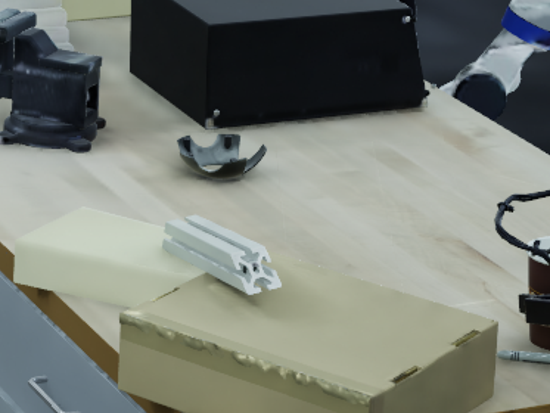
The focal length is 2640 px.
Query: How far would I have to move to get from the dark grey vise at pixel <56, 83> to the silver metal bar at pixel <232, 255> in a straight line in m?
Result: Around 0.76 metres.
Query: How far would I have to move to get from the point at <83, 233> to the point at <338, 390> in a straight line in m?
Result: Around 0.54 metres.
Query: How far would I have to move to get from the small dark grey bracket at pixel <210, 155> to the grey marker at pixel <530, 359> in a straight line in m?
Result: Around 0.69 metres.
